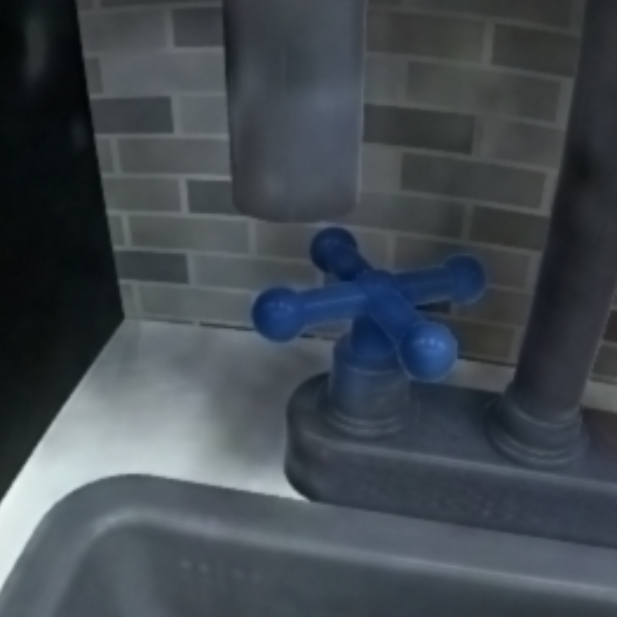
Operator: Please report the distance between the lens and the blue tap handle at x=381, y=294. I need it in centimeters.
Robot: 15.4
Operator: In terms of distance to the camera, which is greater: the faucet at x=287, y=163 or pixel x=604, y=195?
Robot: pixel x=604, y=195
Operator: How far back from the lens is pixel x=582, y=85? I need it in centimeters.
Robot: 12.2
